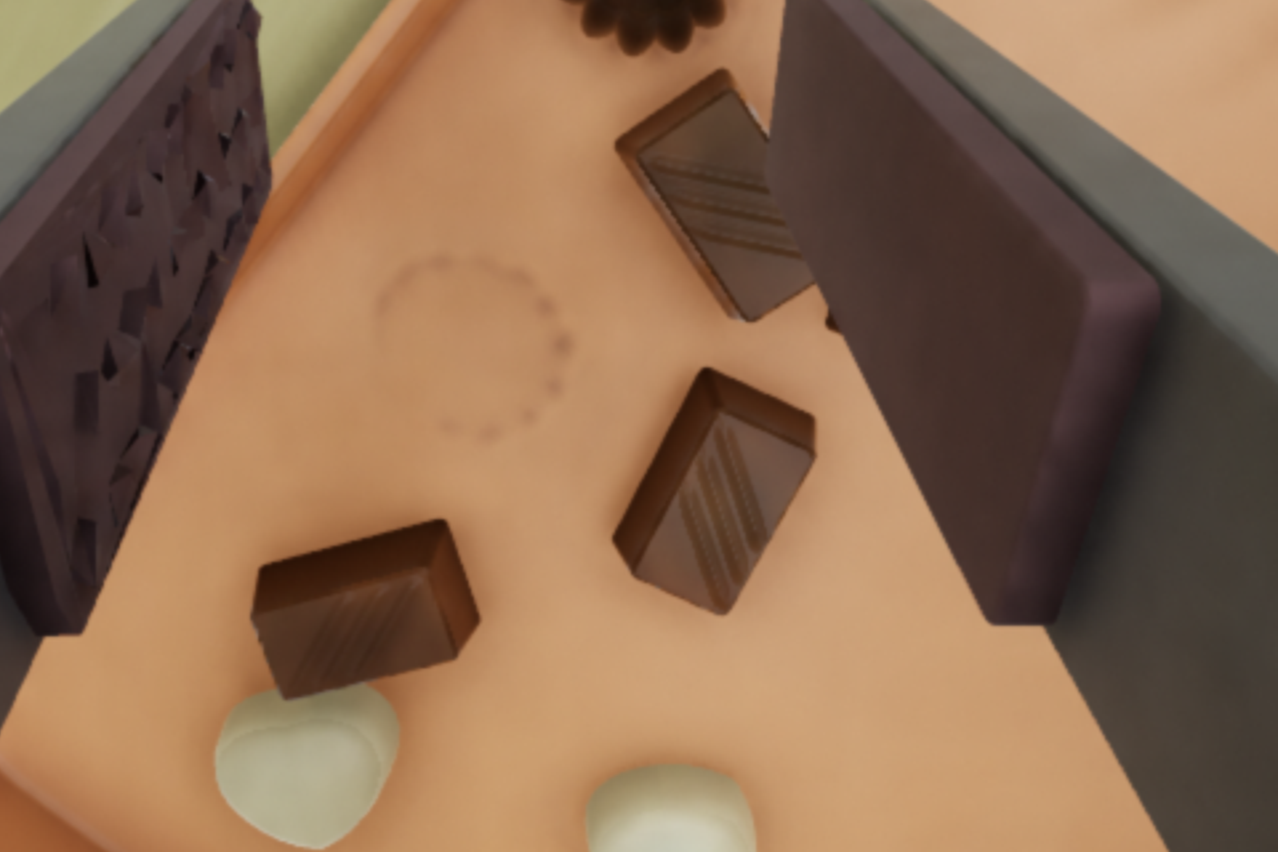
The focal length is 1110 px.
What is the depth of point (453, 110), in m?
0.183
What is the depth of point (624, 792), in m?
0.202
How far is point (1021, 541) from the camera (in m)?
0.051
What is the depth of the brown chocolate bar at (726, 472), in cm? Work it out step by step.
True span ≈ 3.7 cm
Edges: (664, 591), (768, 394)
Apparent span = √((768 − 664)² + (591 − 394)²) = 223 px
Depth = focal length × true span ÷ apparent span = 1110 × 3.7 ÷ 223 = 18.4 cm
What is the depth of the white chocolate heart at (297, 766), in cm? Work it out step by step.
True span ≈ 3.1 cm
Edges: (215, 766), (390, 766)
Apparent span = 390 − 215 = 175 px
Depth = focal length × true span ÷ apparent span = 1110 × 3.1 ÷ 175 = 19.7 cm
